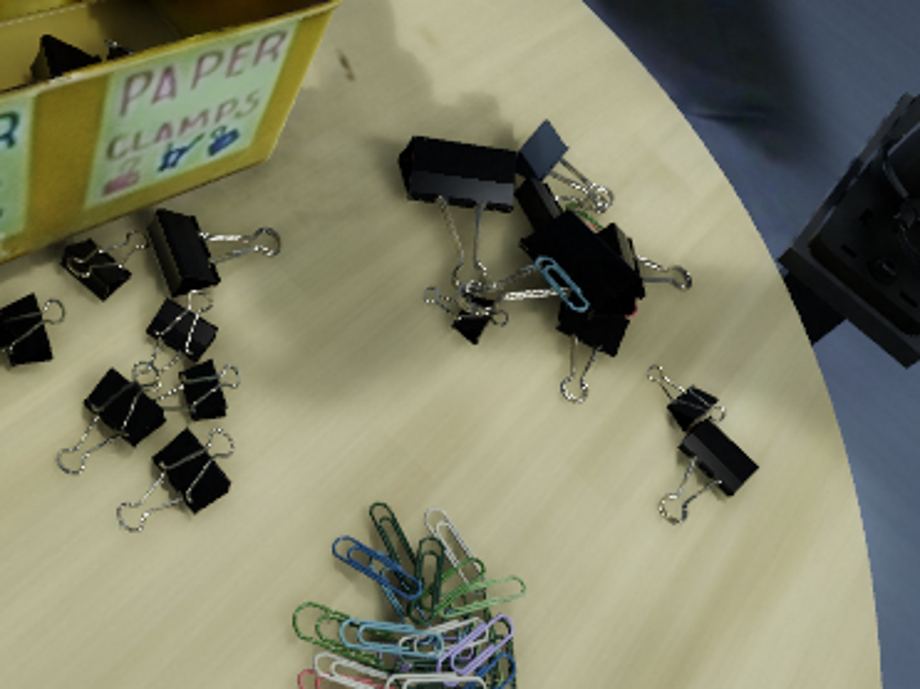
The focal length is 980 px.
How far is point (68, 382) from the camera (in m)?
0.34
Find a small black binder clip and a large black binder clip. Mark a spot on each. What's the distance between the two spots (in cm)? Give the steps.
Small black binder clip: pixel (177, 464), depth: about 32.8 cm
Large black binder clip: pixel (484, 177), depth: about 45.1 cm
Offset across the image: about 15.3 cm
Depth offset = 45.1 - 32.8 = 12.3 cm
Straight-line distance = sqrt(offset across the image^2 + depth offset^2) = sqrt(15.3^2 + 12.3^2) = 19.6 cm
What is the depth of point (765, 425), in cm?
43.4
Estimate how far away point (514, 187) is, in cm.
47.5
